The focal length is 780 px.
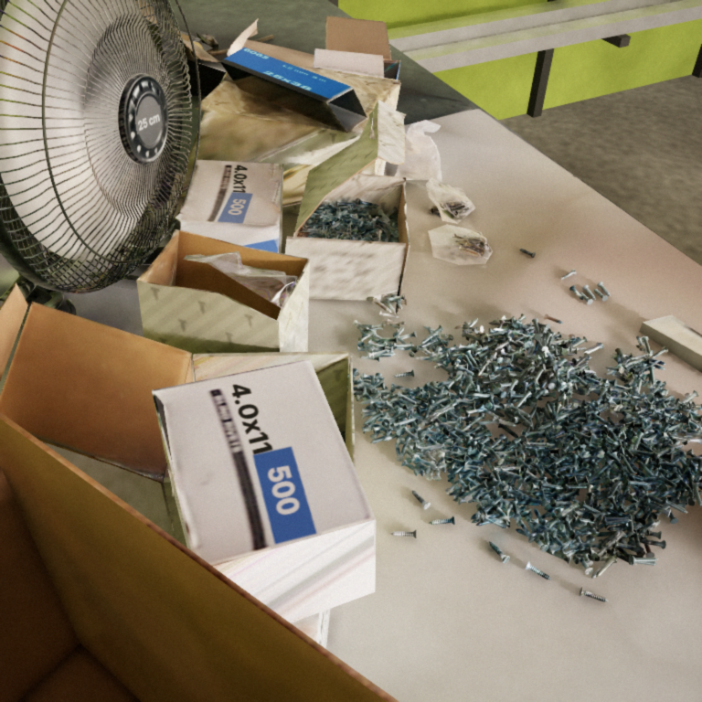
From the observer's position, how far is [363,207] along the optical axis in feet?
2.836

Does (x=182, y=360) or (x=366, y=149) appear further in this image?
(x=366, y=149)

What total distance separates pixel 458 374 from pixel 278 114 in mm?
355

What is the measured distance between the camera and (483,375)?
0.720m

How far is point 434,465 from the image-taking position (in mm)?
629

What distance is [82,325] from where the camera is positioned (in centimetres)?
57.5

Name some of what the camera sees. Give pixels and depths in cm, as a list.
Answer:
- desk fan [55, 178]: 61.8 cm
- cream rectangular bar [673, 335]: 75.6 cm
- white box [295, 548]: 38.8 cm
- small bag [467, 243]: 87.1 cm

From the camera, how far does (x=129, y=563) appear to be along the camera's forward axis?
356mm

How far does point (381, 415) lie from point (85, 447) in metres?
0.263

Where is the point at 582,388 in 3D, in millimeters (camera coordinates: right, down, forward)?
(212, 34, 710)

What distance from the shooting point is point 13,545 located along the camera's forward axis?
0.432 meters

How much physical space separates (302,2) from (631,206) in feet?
4.750

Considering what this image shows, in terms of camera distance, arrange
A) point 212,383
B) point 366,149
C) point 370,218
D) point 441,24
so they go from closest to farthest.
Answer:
point 212,383 → point 366,149 → point 370,218 → point 441,24

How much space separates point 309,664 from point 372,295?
0.539 m

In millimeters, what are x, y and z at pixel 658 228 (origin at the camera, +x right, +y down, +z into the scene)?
(967, -387, 2441)

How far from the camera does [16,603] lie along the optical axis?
0.453 metres

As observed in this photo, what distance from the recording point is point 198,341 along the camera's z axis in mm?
635

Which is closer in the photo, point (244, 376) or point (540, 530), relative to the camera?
point (244, 376)
